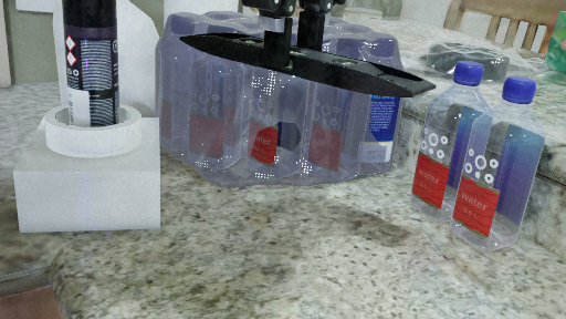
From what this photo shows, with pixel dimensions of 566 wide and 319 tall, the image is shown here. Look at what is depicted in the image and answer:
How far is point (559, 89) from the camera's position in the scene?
0.809 m

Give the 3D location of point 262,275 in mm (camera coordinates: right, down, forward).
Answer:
(-19, 107, 516)

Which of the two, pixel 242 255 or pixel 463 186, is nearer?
pixel 242 255

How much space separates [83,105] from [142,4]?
1.806ft

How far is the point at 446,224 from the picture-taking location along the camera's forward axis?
64.1cm

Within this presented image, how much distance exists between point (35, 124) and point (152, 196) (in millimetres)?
360

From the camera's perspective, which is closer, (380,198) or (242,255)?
(242,255)

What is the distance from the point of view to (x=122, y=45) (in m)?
0.755

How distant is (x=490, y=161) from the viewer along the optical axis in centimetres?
56.0

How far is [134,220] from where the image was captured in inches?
22.34

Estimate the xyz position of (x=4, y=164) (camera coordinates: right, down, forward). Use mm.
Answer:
(-344, 6, 687)

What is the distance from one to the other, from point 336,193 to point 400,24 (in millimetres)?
659

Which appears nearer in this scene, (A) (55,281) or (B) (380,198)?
(A) (55,281)

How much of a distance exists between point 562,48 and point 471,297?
58.4cm

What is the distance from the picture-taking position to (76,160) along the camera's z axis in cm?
55.9

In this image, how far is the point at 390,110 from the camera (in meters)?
0.716

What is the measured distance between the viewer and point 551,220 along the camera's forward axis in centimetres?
59.9
